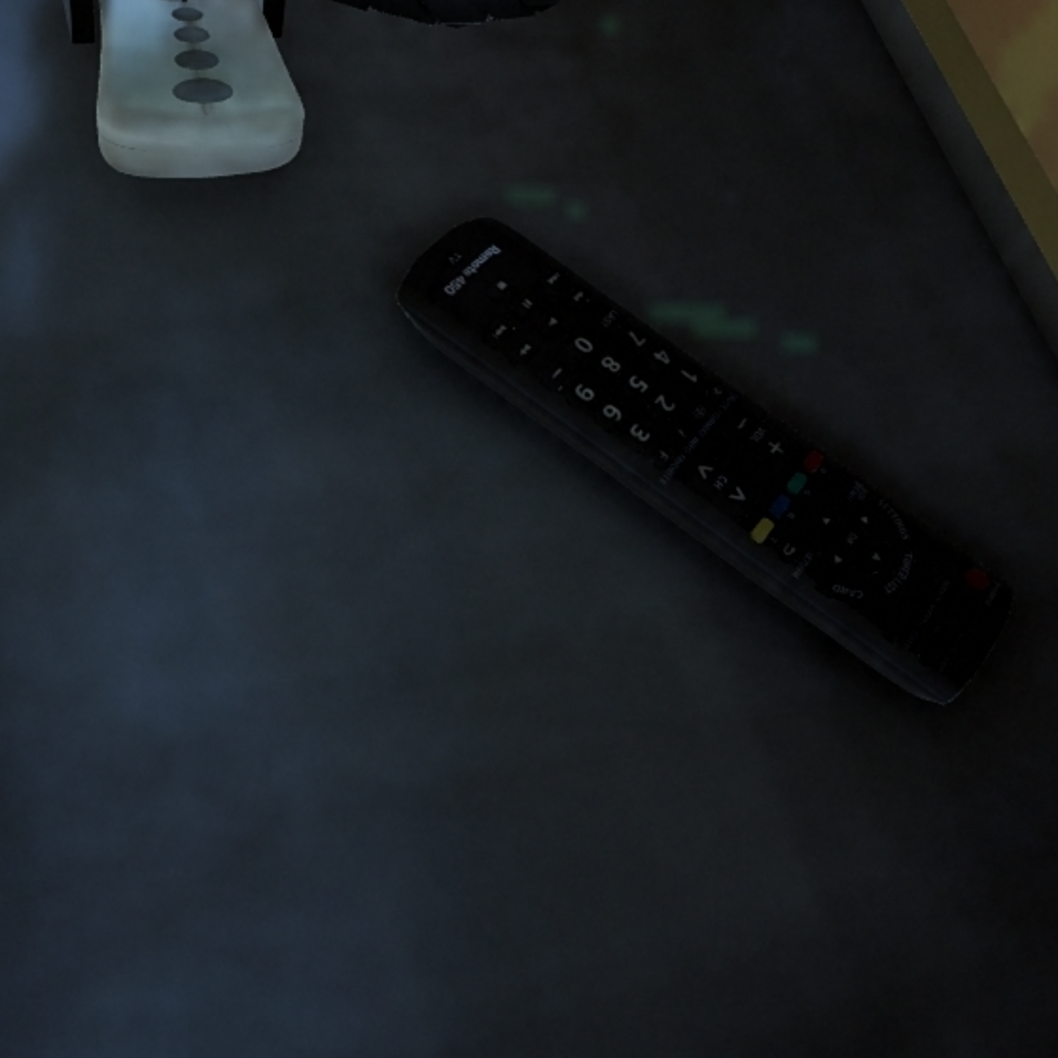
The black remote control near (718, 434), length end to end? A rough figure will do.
0.21m
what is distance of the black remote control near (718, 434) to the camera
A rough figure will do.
0.44m
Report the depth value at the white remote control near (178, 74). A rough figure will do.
0.43m
